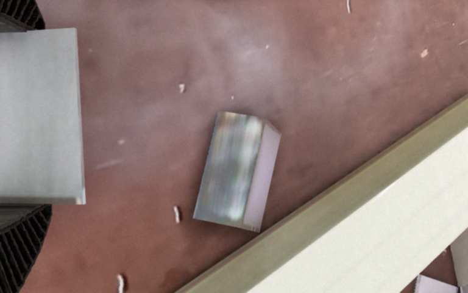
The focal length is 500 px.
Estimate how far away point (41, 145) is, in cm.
16.8
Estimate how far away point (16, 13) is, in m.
0.162
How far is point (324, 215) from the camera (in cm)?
27.6
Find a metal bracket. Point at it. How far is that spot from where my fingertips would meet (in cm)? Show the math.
Where the fingertips would meet: at (19, 120), depth ≈ 18.7 cm
Metal bracket: at (236, 144), depth ≈ 25.5 cm
Ahead = object depth - fingertip depth = 25.5 - 18.7 = 6.8 cm
Right of the fingertips ≈ 8.1 cm
Down from the fingertips ≈ 0.8 cm
Total distance = √(ahead² + right² + down²) = √(6.8² + 8.1² + 0.8²) = 10.6 cm
